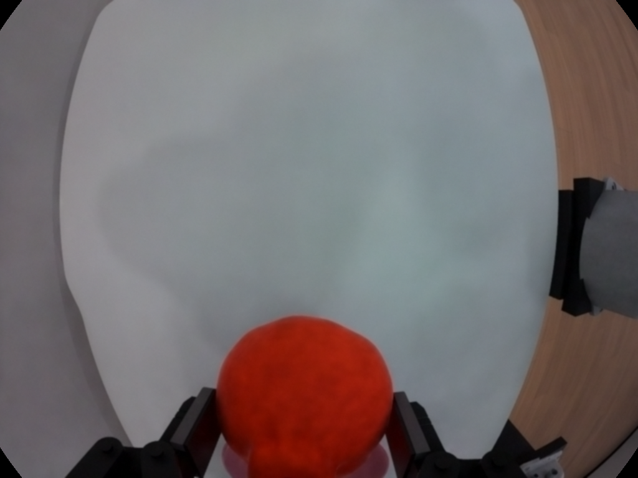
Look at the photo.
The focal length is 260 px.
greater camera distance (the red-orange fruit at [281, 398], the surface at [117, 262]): The surface at [117, 262]
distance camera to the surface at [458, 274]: 221 millimeters
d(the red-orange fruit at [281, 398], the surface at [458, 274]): 206 millimeters
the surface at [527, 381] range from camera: 1064 millimeters
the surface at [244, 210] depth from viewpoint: 214 millimeters
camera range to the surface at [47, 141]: 175 millimeters
